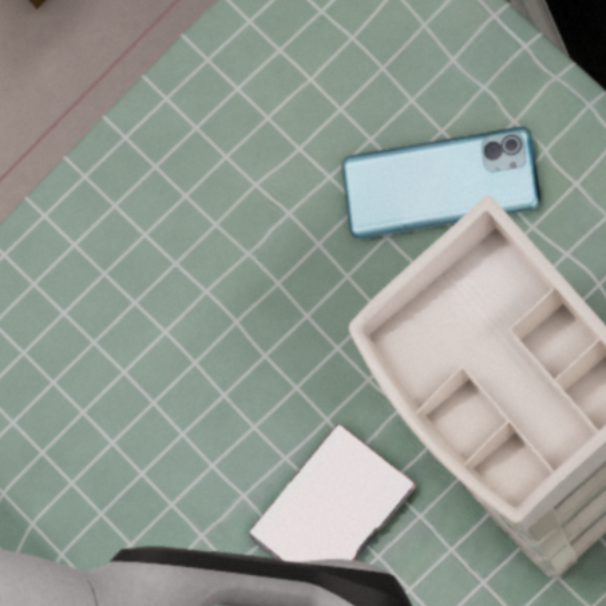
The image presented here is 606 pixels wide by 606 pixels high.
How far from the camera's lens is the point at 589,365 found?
3.35 metres

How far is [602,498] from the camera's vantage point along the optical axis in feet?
11.28

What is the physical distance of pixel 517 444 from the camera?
3.35 meters

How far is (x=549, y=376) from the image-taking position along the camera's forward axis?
130.67 inches

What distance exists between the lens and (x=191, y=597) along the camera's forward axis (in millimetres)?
2979

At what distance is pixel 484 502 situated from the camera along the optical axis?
3.34 meters

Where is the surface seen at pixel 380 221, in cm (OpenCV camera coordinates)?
(6.5, -6.9, 361.3)

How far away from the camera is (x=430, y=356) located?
3.38 m

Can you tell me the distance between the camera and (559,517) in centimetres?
338.5

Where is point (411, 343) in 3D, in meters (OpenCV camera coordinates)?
(0.086, 0.032, 3.389)
